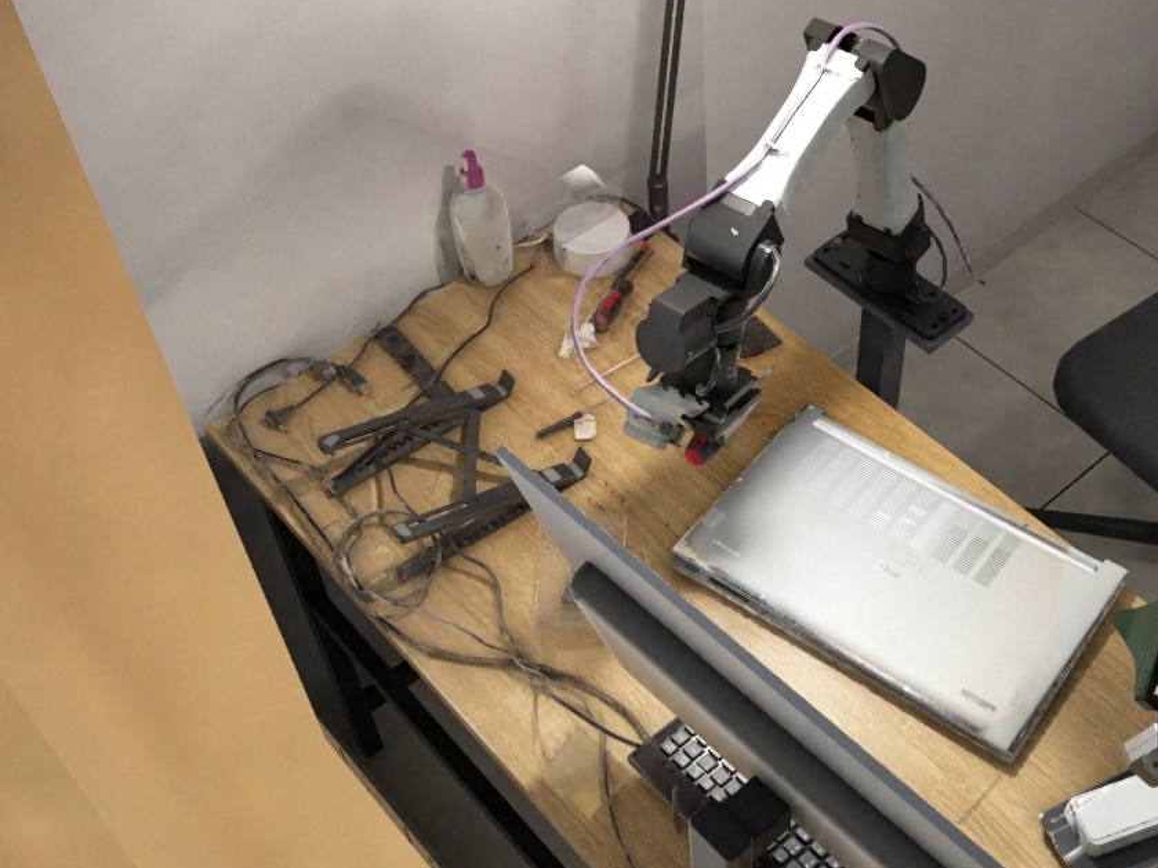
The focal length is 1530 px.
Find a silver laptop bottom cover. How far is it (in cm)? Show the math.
Position in the image: (881, 541)
Edge pixels: (745, 470), (1066, 662)
Size in pixels = √((1066 - 745)² + (662 - 470)²) = 374 px
Physical size ≈ 39.3 cm
Distance = focal length · physical size / size in pixels = 1530 · 39.3 / 374 = 160.8 cm
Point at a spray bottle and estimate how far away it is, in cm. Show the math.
Position in the image: (469, 214)
Edge pixels: (455, 238), (510, 229)
Size in pixels = √((510 - 455)² + (238 - 229)²) = 56 px
Physical size ≈ 6.6 cm
Distance = focal length · physical size / size in pixels = 1530 · 6.6 / 56 = 180.3 cm
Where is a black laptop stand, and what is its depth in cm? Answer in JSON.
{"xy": [435, 416], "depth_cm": 170.3}
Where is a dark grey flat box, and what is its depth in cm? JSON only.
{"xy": [1146, 865], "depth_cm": 136.3}
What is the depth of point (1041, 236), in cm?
301.9
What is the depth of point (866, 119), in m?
1.572
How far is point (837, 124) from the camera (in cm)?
147.8
